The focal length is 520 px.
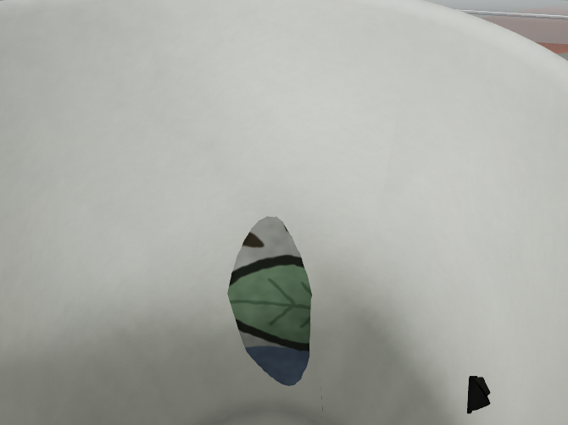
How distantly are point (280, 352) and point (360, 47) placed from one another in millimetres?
78

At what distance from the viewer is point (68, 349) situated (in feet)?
0.303

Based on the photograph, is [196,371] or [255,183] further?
[196,371]

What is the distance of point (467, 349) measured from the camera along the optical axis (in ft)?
0.250

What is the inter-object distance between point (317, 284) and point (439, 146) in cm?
4.7

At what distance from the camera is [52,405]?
0.294 ft

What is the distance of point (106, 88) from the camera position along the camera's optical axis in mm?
82

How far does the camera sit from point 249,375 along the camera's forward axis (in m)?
0.133

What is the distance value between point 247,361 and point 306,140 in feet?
0.209

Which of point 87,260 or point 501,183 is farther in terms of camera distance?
point 87,260

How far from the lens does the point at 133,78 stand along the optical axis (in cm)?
8.4

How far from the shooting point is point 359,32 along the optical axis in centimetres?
7.8

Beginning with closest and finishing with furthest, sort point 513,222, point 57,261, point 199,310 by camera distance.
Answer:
point 513,222 < point 57,261 < point 199,310

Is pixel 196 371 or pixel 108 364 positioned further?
pixel 196 371

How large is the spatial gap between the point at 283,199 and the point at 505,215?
0.046 metres

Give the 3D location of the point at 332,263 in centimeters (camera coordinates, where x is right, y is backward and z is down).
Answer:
(1.0, -10.7, 1.1)

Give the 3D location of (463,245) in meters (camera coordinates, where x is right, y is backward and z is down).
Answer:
(0.027, -0.076, 0.005)

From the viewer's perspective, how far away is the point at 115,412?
4.27 inches

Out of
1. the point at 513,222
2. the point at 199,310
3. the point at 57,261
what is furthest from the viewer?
the point at 199,310

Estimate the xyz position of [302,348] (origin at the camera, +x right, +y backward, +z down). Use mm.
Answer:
(4, -126, 33)

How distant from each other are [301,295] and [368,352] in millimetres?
19

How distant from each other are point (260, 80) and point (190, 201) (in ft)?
0.090

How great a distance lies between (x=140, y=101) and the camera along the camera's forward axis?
86 mm
